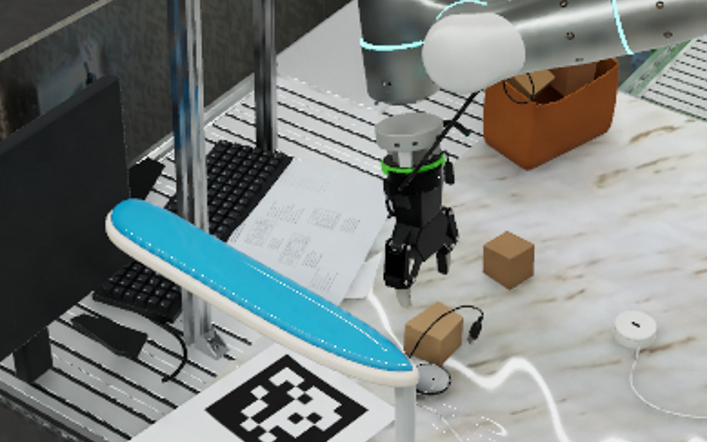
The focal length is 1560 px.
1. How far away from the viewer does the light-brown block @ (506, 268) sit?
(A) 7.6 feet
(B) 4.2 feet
A
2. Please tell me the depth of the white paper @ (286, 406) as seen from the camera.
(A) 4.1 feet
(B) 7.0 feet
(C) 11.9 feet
B
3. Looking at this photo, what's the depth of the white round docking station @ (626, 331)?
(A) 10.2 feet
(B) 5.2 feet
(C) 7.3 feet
C
